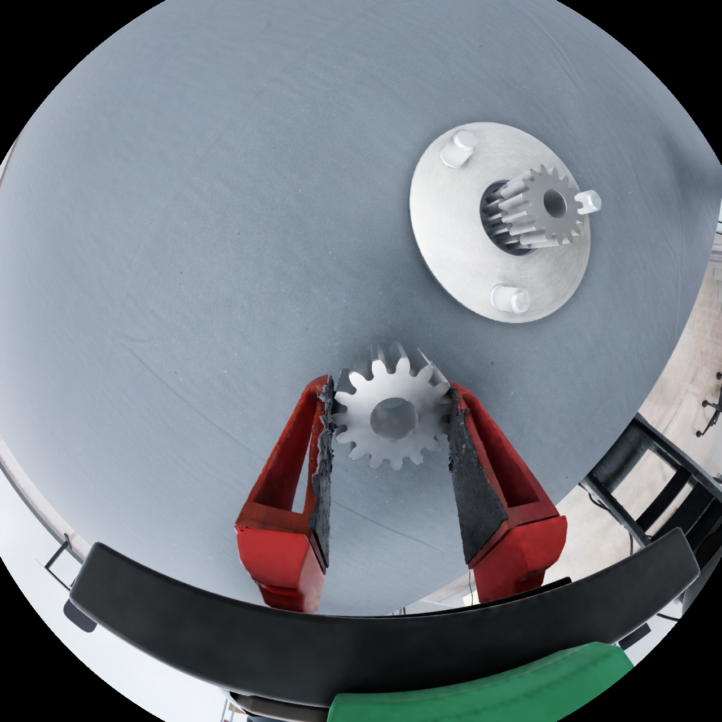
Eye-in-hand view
Work out how much farther pixel (429, 559) lies from the camera than the gear seen at (374, 384) does. [centimetres] Answer in a sentence.
The range offset of pixel (429, 559) beyond the gear seen at (374, 384) is 15.4 centimeters.
What's the depth to pixel (407, 117), in centimetres? Answer in a sentence.
Pixel (407, 117) appears at a camera distance of 13.2 centimeters.
In this photo, does pixel (625, 455) lie less than 75 centimeters from the point the shot was taken from? True or false?
true
how far the gear seen at (374, 384) from pixel (522, 521)
[centimetres] Answer in a sentence.
The distance from the gear seen at (374, 384) to pixel (522, 521) is 5.7 centimeters.
Find how much deeper pixel (208, 311) is than pixel (522, 521) in this image. [centimetres] Answer in a sentence.
Measured from the camera, pixel (208, 311) sits behind pixel (522, 521) by 12.6 centimeters.
